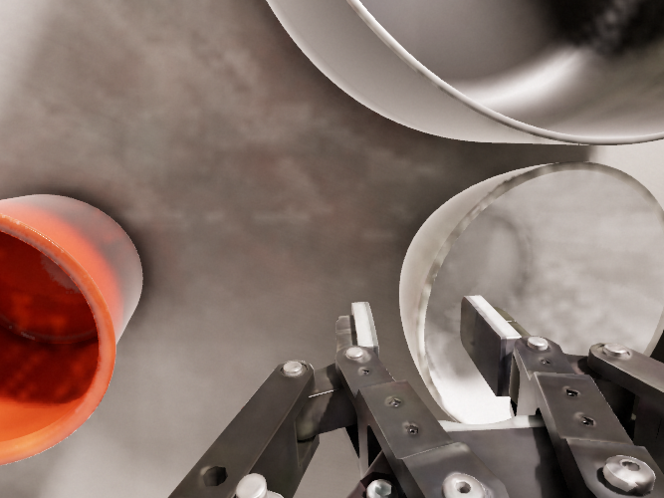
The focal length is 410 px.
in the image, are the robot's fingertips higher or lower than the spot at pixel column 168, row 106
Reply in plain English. The robot's fingertips are lower in the image.
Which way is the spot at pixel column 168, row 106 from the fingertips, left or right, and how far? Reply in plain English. I need to move sideways to line up with the spot at pixel column 168, row 106, and the move is 4.4 in to the left.
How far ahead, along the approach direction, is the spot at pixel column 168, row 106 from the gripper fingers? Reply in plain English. Ignoring sideways offset, the spot at pixel column 168, row 106 is ahead of the fingertips along the gripper's pointing direction by 2.2 in.
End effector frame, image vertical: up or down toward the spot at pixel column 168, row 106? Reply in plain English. In my own camera frame, to point at the spot at pixel column 168, row 106 I have to go up.
